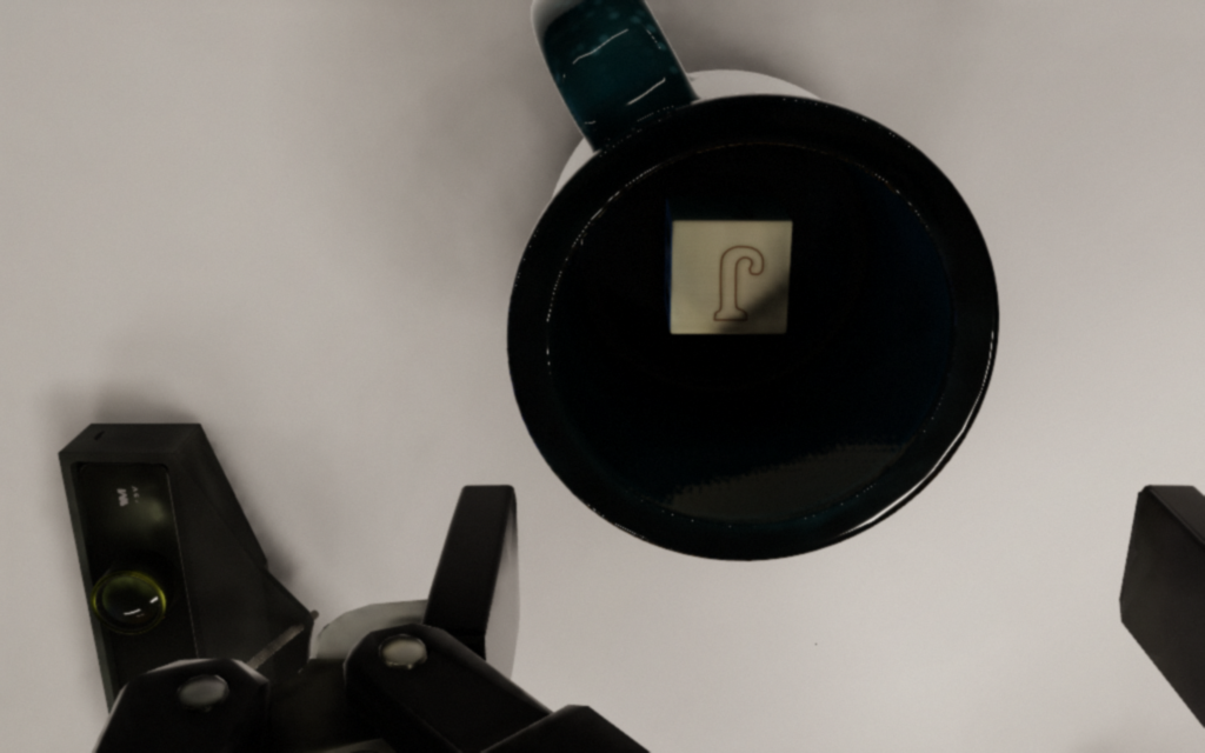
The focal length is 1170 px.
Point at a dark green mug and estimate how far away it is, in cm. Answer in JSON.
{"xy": [776, 418], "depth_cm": 30.8}
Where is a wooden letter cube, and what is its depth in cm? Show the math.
Pixel: (740, 242)
Edges: (665, 265), (789, 265)
Size in the image = 789 − 665 = 124 px
Physical size ≈ 3.1 cm
Distance = focal length × physical size ÷ size in the image = 1170 × 3.1 ÷ 124 = 29.2 cm
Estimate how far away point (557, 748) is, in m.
0.094
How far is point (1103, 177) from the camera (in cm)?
32.4
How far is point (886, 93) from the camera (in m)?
0.316
